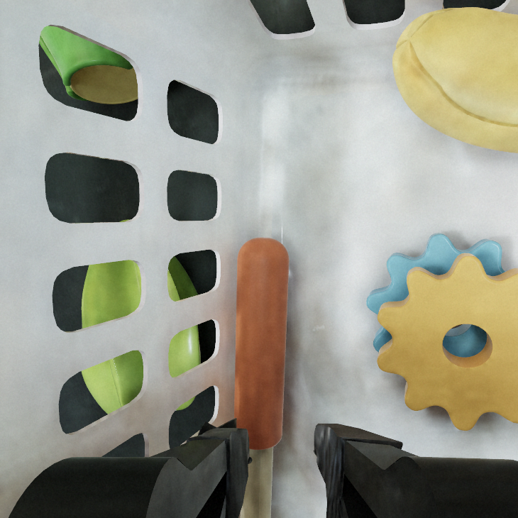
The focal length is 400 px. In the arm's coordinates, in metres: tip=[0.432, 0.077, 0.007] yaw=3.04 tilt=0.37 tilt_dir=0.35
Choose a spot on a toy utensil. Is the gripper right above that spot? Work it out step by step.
Toy utensil: pixel (269, 307)
Going straight down, the gripper lands at: (304, 401)
Offset right in the picture ~ -0.008 m
Offset up in the picture ~ 0.041 m
Picture right, in the arm's axes = (cos(yaw), sin(yaw)) = (cos(3.04), sin(3.04)) = (-0.995, 0.101)
Picture up, in the arm's axes = (-sin(yaw), cos(yaw)) = (-0.101, -0.995)
Move = offset right * picture right + offset up * picture up = -0.008 * (-0.995, 0.101) + 0.041 * (-0.101, -0.995) = (0.004, -0.042) m
Goal = tip + move = (0.432, 0.077) + (0.004, -0.042) = (0.436, 0.035) m
Length of the move = sqrt(0.004**2 + (-0.042)**2) = 0.042 m
Lined up (within 0.02 m)? 0.042 >= 0.02, so no
